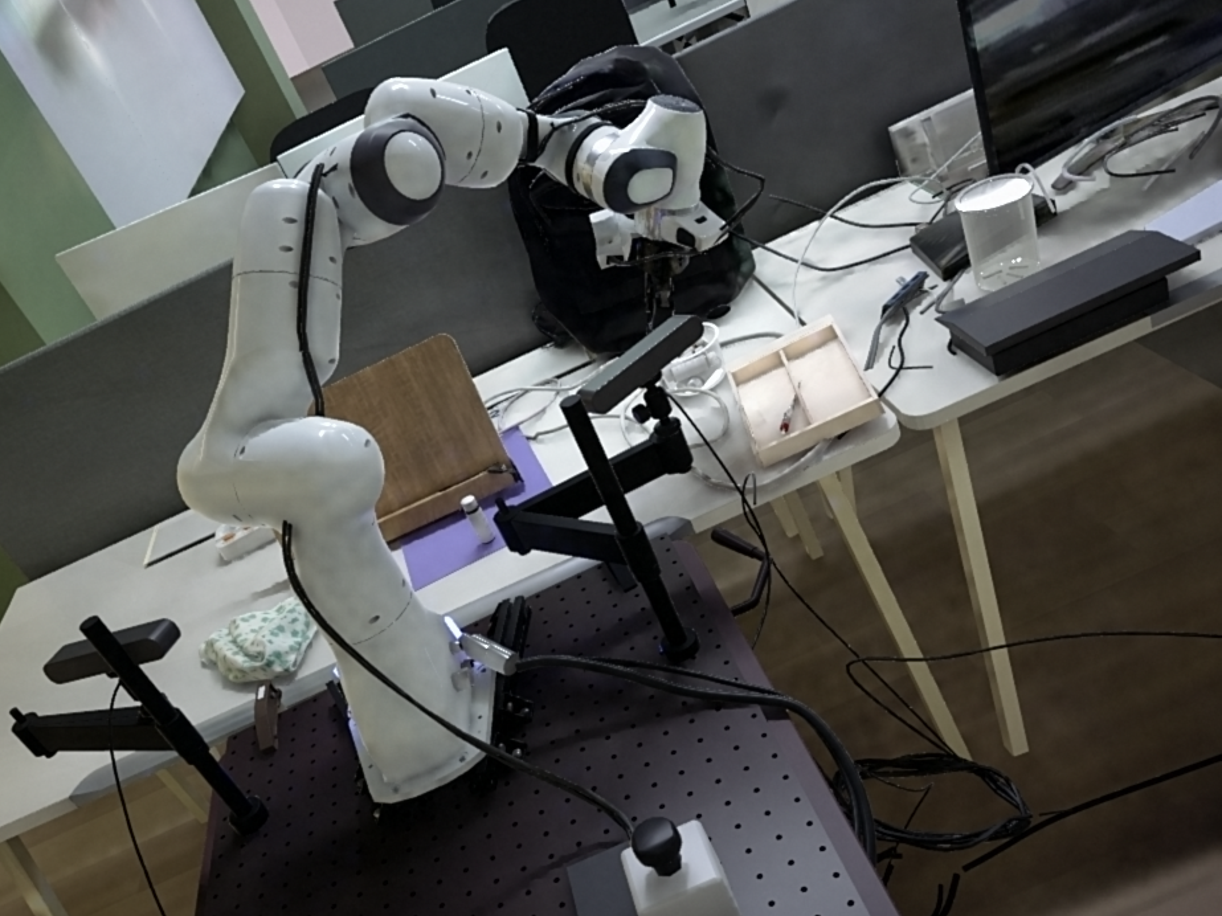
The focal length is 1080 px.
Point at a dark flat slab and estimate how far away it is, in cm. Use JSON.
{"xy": [1107, 260], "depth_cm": 148.4}
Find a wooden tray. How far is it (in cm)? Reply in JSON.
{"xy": [847, 401], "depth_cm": 152.7}
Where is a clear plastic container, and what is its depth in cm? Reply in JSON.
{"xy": [1008, 262], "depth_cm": 159.8}
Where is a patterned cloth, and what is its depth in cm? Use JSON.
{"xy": [272, 649], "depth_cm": 155.7}
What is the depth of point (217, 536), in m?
1.947
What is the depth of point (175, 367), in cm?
208.3
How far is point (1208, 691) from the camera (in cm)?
178.4
